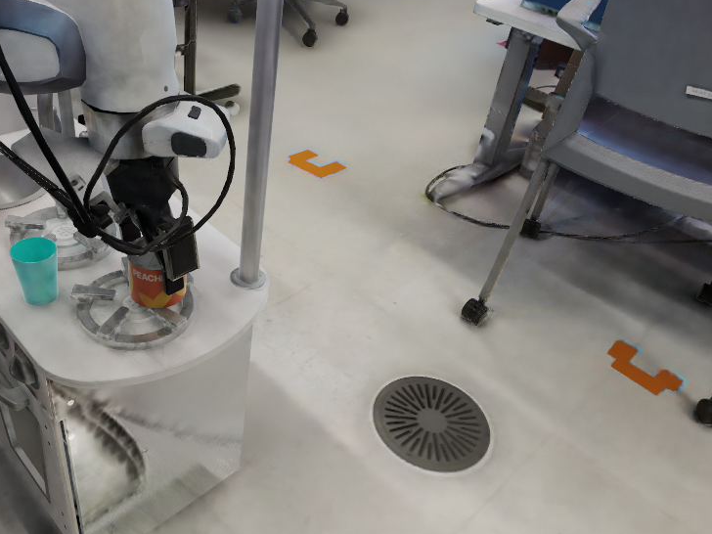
(1) How far back from the lens is the toy oven door at (7, 402)? (in mm)
Solution: 739
(2) Measured from the camera, is the teal cup at (41, 274) farther than the spot at (17, 29)?
Solution: Yep
(3) In this picture, how far from the camera is the spot at (23, 200)? (in mm)
Solution: 858
(4) Please estimate how far the teal cup at (41, 274) lies from the spot at (569, 155). (in mm)
Solution: 1013
(5) Tell me which of the spot at (22, 258) and the spot at (569, 155) is more distant from the lens.
Solution: spot at (569, 155)
(6) What is the depth value of the spot at (616, 166)? (in mm)
Solution: 1260
(7) Which of these two is further from the camera: the spot at (613, 20), the spot at (89, 262)?
Solution: spot at (613, 20)
